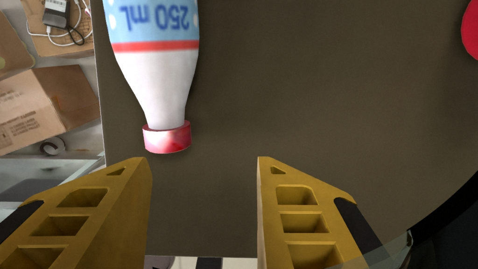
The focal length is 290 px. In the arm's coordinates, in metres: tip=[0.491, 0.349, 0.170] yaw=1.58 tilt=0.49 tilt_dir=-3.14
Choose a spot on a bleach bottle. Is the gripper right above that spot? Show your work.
Bleach bottle: pixel (150, 70)
Going straight down, the gripper lands at: (217, 116)
Gap right in the picture ≈ -0.029 m
Gap up in the picture ≈ 0.031 m
Picture right, in the arm's axes = (cos(yaw), sin(yaw)) = (cos(1.58), sin(1.58)) = (-0.009, 1.000)
Picture up, in the arm's axes = (-sin(yaw), cos(yaw)) = (-1.000, -0.009)
Move = gap right * picture right + gap up * picture up = -0.029 * (-0.009, 1.000) + 0.031 * (-1.000, -0.009) = (-0.031, -0.029) m
Target = tip + move = (0.491, 0.349) + (-0.031, -0.029) = (0.460, 0.320) m
Length of the move = sqrt((-0.031)^2 + (-0.029)^2) = 0.042 m
Lined up (within 0.02 m)? 0.042 >= 0.02, so no
